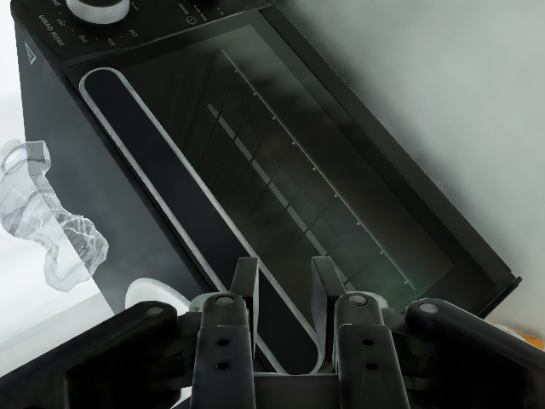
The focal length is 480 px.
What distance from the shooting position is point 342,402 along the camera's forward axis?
0.274 ft

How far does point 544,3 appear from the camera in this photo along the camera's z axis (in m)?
0.272

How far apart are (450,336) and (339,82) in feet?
0.928

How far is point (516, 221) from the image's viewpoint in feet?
1.099

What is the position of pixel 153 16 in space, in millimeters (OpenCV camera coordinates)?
(-89, -140, 356)

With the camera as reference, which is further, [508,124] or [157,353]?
[508,124]

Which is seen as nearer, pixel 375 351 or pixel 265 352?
pixel 375 351

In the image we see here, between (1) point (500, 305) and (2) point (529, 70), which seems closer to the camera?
(2) point (529, 70)

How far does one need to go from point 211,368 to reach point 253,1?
1.197ft

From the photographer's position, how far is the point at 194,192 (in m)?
0.250

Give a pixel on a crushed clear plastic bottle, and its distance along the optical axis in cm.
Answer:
(36, 223), 36.2 cm

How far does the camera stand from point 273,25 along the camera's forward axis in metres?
0.380

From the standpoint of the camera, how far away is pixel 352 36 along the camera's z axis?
377mm

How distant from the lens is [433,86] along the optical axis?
342 mm

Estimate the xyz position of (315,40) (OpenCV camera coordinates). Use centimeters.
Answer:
(3.7, -14.0, 40.6)

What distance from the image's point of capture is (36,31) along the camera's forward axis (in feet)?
1.063

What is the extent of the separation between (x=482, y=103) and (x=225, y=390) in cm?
29.7

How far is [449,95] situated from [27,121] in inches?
13.50
